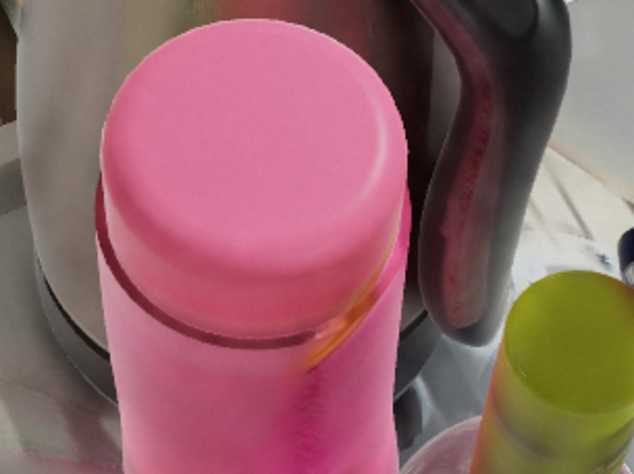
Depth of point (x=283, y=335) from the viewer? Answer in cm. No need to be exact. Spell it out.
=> forty-five centimetres
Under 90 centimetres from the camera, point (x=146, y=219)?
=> yes
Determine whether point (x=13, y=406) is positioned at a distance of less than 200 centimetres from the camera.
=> yes
